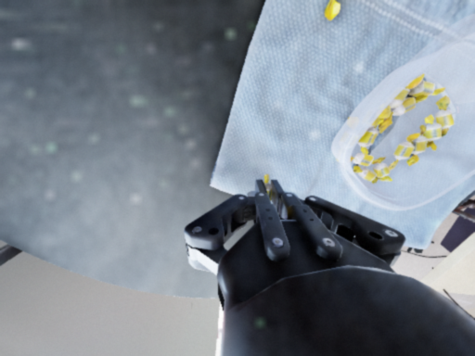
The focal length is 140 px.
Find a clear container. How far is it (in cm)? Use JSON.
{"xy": [436, 61], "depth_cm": 15.3}
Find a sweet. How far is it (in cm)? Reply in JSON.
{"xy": [370, 139], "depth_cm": 19.3}
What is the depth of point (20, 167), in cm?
23.5
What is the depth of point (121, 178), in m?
0.243
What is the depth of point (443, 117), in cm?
18.2
